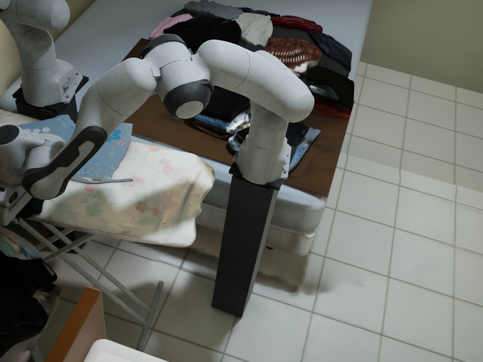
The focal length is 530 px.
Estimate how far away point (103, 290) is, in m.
2.025
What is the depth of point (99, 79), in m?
1.208
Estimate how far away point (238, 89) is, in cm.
131.0
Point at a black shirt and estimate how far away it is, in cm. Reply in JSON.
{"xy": [343, 91], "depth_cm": 232.8}
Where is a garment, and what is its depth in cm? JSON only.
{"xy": [222, 9], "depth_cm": 256.0}
